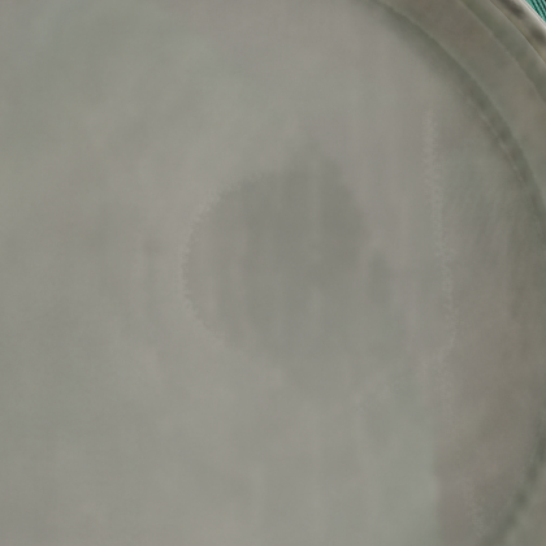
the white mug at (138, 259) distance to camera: 1.3 inches
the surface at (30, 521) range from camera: 1.3 inches
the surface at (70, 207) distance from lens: 1.3 inches
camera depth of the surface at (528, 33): 1.2 inches
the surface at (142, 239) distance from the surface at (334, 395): 0.7 inches
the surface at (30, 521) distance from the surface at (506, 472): 1.4 inches
